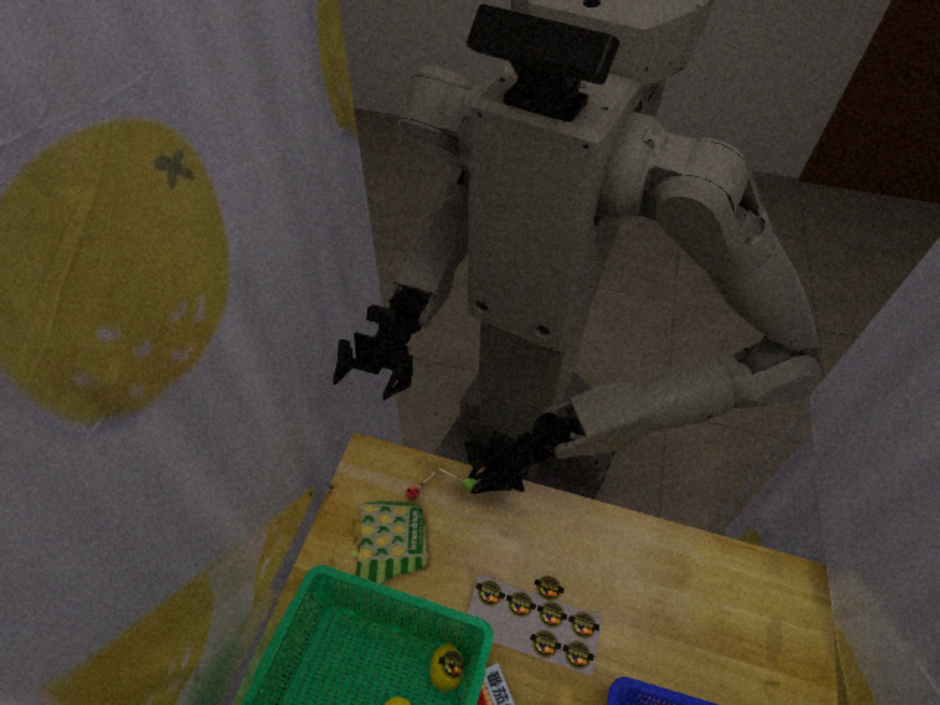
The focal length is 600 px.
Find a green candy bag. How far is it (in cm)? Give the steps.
Pixel: (381, 545)
Edges: (391, 501), (391, 578)
Apparent span = 578 - 501 = 77 px
Actual span ~ 15.5 cm
Distance = focal length * actual span / apparent span = 600 * 15.5 / 77 = 120.8 cm
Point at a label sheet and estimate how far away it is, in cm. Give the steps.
Pixel: (555, 630)
Edges: (470, 602), (597, 646)
Apparent span = sqrt((597 - 470)**2 + (646 - 602)**2) = 134 px
Actual span ~ 24.3 cm
Distance = focal length * actual span / apparent span = 600 * 24.3 / 134 = 108.8 cm
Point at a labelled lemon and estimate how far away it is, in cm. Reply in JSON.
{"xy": [444, 671], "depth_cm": 101.1}
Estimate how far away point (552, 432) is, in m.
1.050
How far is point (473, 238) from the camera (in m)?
0.972
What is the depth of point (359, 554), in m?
1.189
